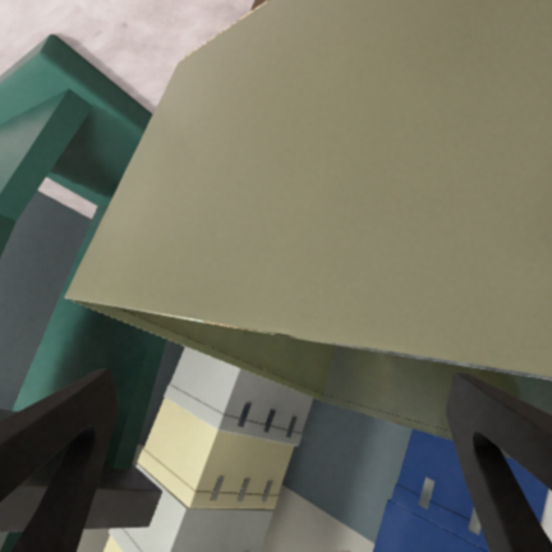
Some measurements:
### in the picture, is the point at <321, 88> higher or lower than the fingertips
In the picture, the point at <321, 88> appears higher than the fingertips.

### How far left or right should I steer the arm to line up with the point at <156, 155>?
12.1cm left.

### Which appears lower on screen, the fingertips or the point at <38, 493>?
In the picture, the point at <38, 493> appears lower than the fingertips.

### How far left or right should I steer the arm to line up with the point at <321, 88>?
2.9cm right.

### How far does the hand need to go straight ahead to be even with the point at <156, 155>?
34.6cm more.

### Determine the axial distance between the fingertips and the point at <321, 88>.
Approx. 21.9cm.

